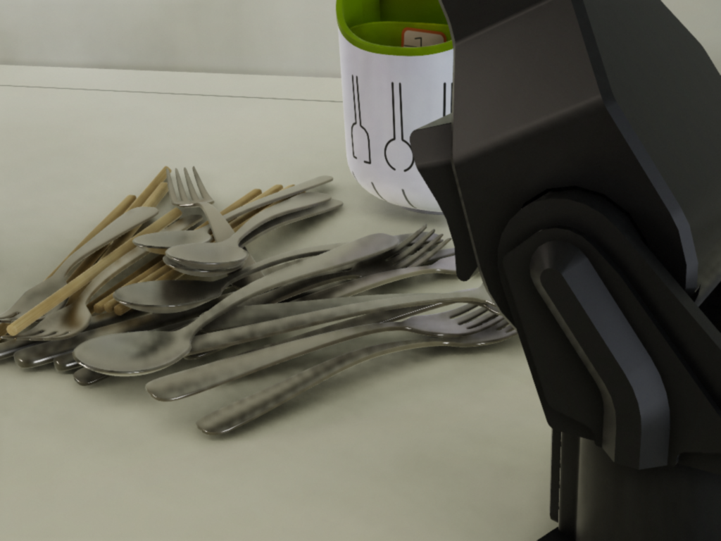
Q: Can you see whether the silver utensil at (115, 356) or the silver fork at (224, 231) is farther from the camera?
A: The silver fork
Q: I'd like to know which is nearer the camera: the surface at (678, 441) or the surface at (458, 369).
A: The surface at (678, 441)
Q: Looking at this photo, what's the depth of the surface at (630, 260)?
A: 24.4 centimetres
